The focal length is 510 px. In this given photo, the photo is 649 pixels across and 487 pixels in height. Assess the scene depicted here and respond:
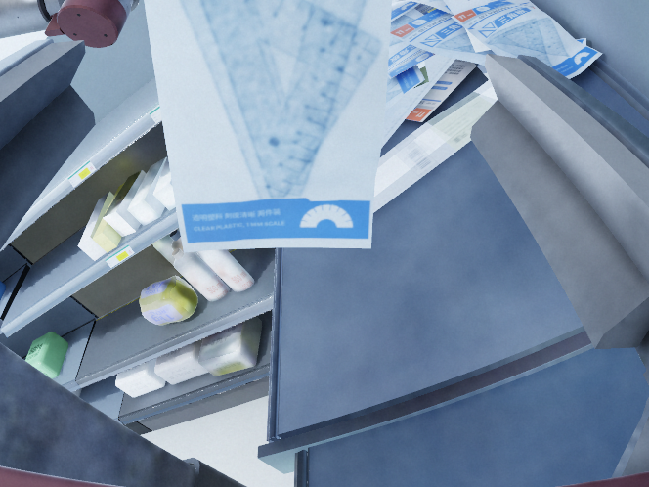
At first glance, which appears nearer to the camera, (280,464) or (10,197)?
(10,197)

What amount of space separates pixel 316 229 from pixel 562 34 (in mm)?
324

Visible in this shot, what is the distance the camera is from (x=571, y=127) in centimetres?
6.5

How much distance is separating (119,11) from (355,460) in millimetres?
479

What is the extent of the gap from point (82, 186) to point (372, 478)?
154.0 centimetres

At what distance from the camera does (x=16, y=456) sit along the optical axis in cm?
39.9

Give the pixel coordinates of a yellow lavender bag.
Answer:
(172, 292)

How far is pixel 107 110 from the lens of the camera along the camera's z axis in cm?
134.8

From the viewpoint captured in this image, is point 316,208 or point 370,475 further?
point 370,475

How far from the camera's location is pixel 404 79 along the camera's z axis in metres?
0.46

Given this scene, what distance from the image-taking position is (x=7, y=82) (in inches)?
2.65

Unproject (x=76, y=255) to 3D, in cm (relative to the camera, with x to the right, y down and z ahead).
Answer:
(-76.9, 3.4, 144.7)

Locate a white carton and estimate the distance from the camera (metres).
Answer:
(88,246), 1.281 metres

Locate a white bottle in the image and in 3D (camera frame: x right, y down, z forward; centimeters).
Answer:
(218, 257), at (-30.2, 4.0, 142.3)

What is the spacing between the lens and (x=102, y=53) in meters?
1.23

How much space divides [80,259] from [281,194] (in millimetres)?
1409

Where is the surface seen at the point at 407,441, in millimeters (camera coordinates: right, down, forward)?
(45, 103, 250)

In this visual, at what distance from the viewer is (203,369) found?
1.68 metres

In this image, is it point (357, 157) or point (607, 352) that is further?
point (607, 352)

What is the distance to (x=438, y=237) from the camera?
0.33 m
